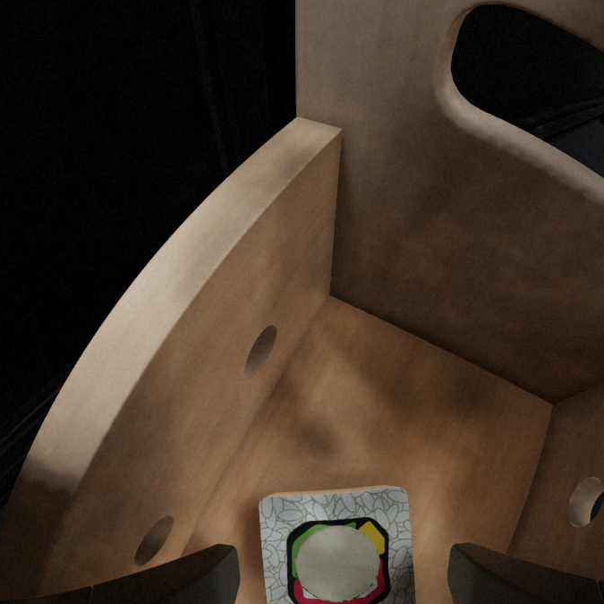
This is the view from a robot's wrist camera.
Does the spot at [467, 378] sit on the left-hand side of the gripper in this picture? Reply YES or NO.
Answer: NO.
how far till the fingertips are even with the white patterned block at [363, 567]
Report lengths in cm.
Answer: Roughly 0.7 cm.
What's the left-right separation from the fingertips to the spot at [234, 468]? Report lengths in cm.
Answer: 3.3 cm to the left.
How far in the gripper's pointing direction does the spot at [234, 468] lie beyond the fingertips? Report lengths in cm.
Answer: Roughly 3.3 cm.
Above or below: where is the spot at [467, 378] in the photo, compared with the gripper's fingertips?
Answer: Above.
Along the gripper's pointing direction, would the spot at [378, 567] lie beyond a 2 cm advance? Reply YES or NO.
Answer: NO.
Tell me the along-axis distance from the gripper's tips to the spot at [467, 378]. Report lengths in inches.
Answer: Roughly 1.8 in.
